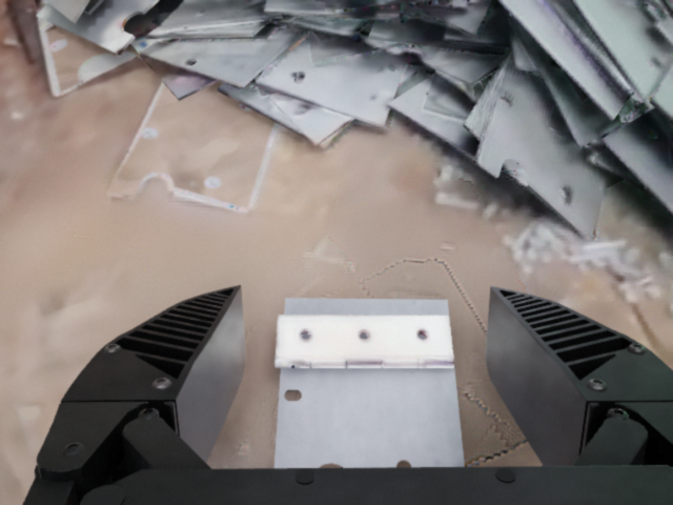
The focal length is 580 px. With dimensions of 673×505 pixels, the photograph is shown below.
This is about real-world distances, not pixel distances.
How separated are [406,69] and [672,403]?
0.194 meters

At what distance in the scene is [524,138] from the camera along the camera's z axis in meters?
0.219

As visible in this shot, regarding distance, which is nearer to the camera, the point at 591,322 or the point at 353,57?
the point at 591,322

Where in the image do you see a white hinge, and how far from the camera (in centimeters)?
(329, 336), 19.1 centimeters

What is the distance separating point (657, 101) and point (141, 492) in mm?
203

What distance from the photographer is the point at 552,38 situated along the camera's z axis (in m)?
0.206

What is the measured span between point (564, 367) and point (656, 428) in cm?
2.3

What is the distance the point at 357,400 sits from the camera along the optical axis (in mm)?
184

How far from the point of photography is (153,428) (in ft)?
0.331

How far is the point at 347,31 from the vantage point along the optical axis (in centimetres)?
24.2

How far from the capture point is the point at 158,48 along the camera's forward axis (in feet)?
0.890

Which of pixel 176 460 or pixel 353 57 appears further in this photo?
pixel 353 57

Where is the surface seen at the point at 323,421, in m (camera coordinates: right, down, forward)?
(-0.004, 0.053, 0.180)

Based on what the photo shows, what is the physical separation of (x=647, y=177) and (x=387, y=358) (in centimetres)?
11.6

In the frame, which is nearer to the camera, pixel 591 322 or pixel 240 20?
pixel 591 322

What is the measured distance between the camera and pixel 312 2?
0.806 feet

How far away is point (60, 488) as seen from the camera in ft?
0.296

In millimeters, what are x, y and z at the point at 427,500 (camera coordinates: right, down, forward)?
(10, 29, 67)
